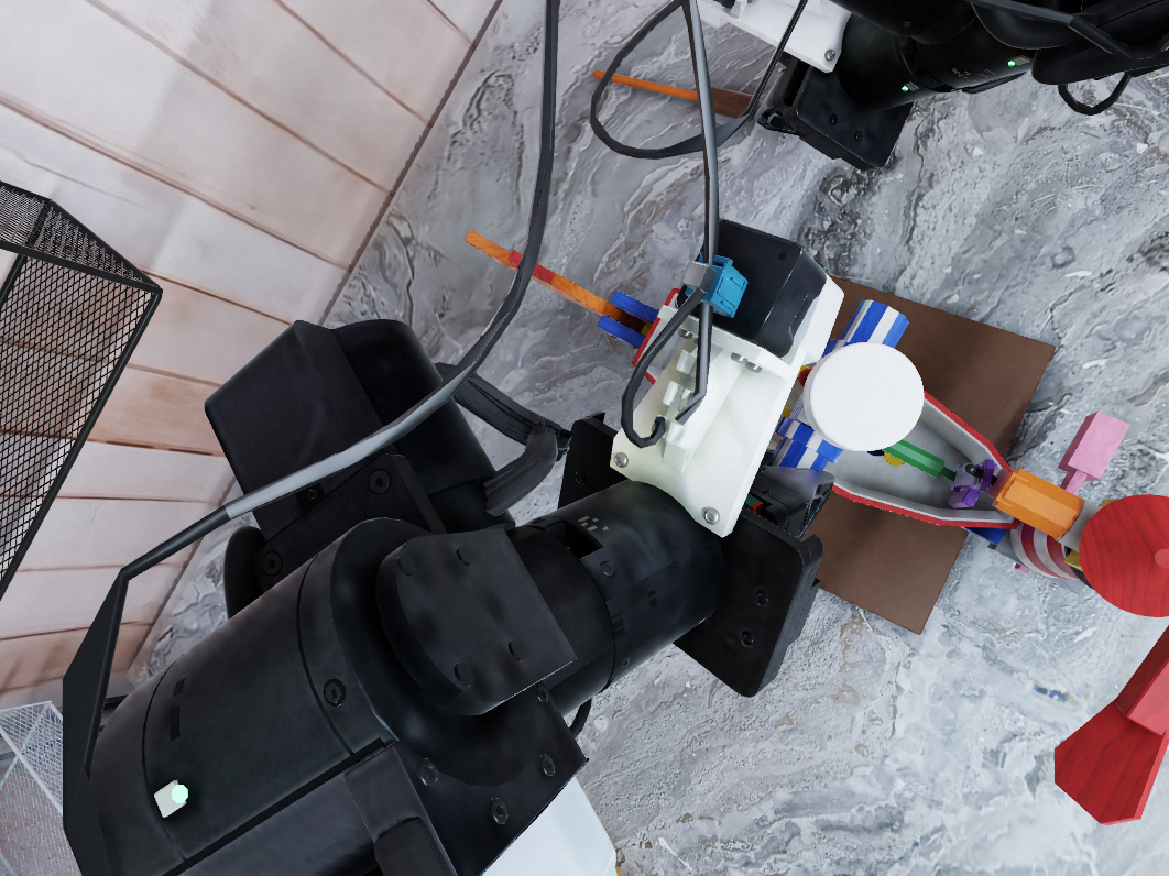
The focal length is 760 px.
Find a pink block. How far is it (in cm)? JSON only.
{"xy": [1090, 467], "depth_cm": 39.7}
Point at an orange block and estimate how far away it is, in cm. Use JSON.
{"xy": [1020, 488], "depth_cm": 28.0}
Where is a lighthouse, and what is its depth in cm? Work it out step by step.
Location: (1159, 577)
Edge pixels: (1118, 499), (1118, 607)
Size in pixels = 607 − 499 = 108 px
Physical size ≈ 3.7 cm
Depth = focal length × physical size ÷ size in pixels = 760 × 3.7 ÷ 108 = 26.0 cm
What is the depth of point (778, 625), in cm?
24.7
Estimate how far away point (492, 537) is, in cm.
17.7
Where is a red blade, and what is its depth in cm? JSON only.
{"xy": [1105, 776], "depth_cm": 27.6}
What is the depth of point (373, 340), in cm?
22.7
